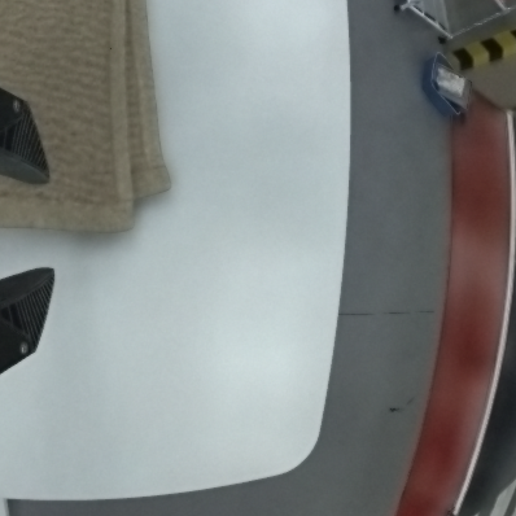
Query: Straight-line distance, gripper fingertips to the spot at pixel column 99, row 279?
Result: Around 6.3 centimetres, I'd say.
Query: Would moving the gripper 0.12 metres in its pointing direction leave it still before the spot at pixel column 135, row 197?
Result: No.
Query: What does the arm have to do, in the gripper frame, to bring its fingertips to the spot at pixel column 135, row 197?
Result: Move the gripper 3.7 centimetres right, 1.8 centimetres up and 5.4 centimetres forward.
